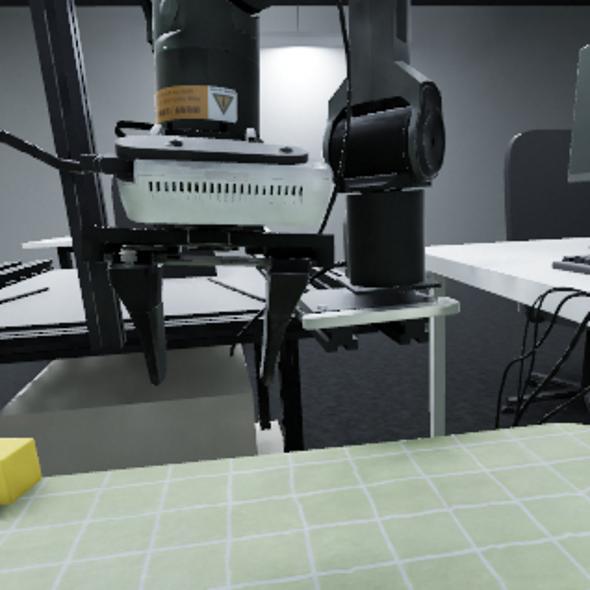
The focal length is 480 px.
The scene depth at pixel (333, 422) is 188.5 cm.
The scene depth at the yellow cube at pixel (13, 464) is 34.2 cm.
The scene depth at pixel (333, 501) is 31.4 cm.
The scene depth at pixel (420, 461) is 36.0 cm.
The scene depth at pixel (303, 401) is 211.2 cm.
The scene depth at pixel (2, 308) is 71.8 cm.
The distance separating pixel (453, 511) and the yellow cube at pixel (13, 464) is roughly 30.9 cm.
In this image, the depth of pixel (362, 524) is roughly 28.9 cm.
